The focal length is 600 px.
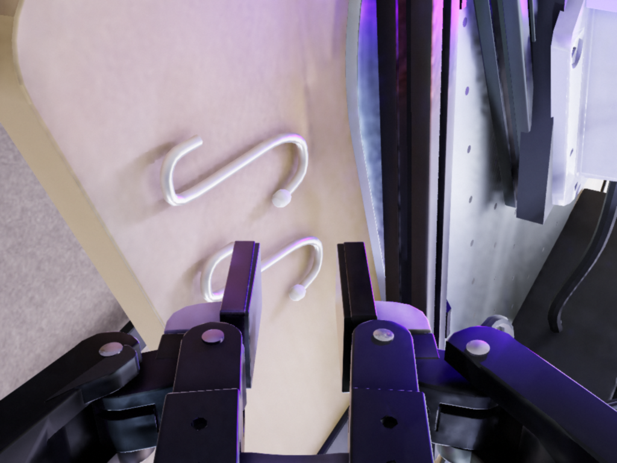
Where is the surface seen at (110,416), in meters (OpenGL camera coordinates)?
(-0.038, -0.036, -0.116)

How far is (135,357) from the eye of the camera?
114 millimetres

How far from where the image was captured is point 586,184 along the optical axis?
735 millimetres

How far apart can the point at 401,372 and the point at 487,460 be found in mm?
27

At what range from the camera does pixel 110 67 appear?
15.5 cm

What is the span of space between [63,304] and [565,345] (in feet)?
3.457

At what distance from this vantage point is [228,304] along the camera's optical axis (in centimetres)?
13.2

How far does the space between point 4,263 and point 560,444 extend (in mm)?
1227

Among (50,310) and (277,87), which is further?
(50,310)

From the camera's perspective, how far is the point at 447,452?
122mm

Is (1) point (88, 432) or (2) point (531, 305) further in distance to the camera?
(2) point (531, 305)

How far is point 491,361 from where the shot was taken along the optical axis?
0.364ft

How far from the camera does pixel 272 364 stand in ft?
0.849

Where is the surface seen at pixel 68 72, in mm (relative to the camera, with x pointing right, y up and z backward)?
(-58, 39, -146)

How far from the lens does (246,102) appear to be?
0.656 feet

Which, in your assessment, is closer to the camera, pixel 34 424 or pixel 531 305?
pixel 34 424

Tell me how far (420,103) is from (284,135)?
0.066 m
